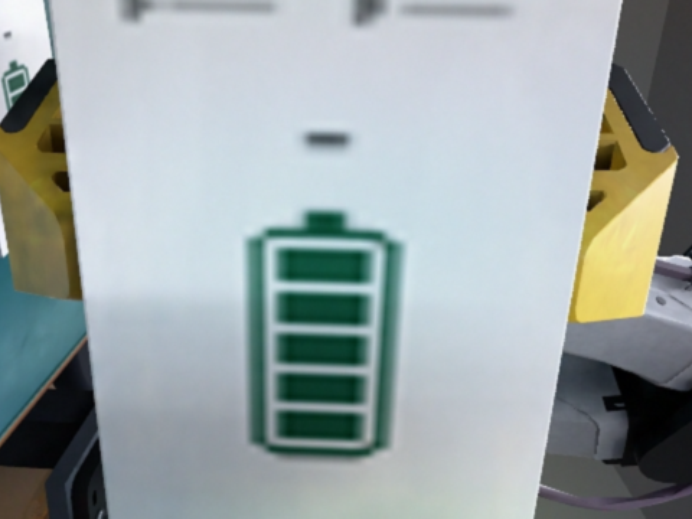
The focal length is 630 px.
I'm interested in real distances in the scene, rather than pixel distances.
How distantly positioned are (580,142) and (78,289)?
0.083m

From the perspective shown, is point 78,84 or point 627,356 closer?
point 78,84

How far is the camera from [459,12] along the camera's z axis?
0.085 meters

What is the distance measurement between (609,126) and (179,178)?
0.086 metres

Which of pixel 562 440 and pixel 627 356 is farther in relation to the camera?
pixel 562 440

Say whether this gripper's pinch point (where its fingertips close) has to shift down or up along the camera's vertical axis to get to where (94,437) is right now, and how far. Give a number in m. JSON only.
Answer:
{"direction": "down", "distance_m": 0.076}

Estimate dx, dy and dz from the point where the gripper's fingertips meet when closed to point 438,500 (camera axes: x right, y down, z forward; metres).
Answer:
(0.023, 0.004, 0.025)

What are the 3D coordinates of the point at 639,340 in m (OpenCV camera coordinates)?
(0.154, 0.043, 0.337)

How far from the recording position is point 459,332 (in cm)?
10.2

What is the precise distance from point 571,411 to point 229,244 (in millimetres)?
348

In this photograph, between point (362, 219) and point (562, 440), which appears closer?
point (362, 219)

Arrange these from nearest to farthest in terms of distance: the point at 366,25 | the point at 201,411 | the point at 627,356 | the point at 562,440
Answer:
the point at 366,25 < the point at 201,411 < the point at 627,356 < the point at 562,440

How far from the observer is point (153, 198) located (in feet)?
0.307

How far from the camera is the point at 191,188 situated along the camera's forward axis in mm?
93

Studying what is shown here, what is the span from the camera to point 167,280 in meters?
0.098

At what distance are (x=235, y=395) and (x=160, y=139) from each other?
44 millimetres

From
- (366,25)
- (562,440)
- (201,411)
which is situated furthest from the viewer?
(562,440)

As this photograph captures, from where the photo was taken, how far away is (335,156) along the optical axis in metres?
0.092

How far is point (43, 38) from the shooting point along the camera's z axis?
284mm

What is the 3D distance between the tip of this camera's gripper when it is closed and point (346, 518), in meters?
0.028

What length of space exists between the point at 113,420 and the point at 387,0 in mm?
81

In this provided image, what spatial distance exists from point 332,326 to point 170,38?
49mm

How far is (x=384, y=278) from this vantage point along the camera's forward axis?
0.098 metres

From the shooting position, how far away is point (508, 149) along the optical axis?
0.301ft

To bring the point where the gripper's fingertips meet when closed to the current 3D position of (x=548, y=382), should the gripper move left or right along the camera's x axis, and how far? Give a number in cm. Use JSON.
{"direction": "right", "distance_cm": 4.0}

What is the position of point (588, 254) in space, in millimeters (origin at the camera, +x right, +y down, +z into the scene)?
(39, -1, 102)

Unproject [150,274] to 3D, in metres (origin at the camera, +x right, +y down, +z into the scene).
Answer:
(-0.031, 0.002, 0.098)
